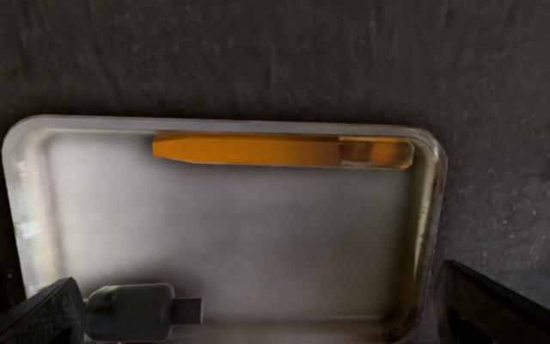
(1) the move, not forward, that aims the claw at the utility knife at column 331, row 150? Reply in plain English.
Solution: 2.6 cm right and 1.9 cm up.
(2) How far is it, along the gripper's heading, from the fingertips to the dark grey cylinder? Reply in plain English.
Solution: 2.0 cm along the approach axis.
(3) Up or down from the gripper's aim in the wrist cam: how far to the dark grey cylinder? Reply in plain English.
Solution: I'd say 3.3 cm down.
